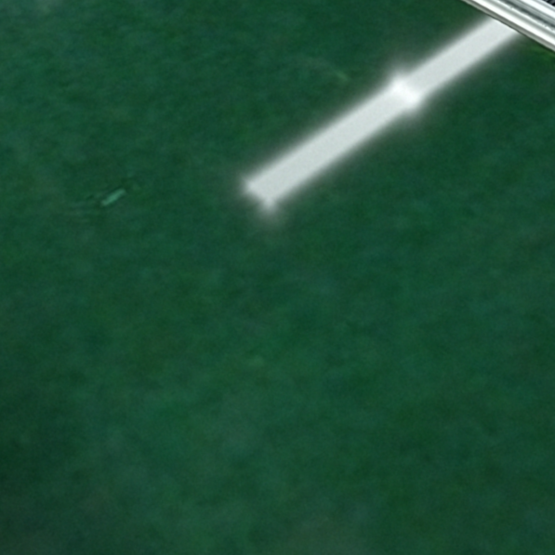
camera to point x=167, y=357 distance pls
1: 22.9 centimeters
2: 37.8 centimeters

1

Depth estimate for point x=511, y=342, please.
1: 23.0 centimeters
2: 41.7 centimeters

1

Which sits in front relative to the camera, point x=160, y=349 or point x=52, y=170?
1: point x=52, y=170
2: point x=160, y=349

2

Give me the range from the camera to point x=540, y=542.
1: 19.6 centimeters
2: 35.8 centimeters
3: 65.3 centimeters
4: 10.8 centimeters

1

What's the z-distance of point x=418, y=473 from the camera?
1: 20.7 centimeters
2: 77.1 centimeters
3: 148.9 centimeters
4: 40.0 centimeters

1

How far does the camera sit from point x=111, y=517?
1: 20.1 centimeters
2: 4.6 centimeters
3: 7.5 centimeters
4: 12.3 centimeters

1

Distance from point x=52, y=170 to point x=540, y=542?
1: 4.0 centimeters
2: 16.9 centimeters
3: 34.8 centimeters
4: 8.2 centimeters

2

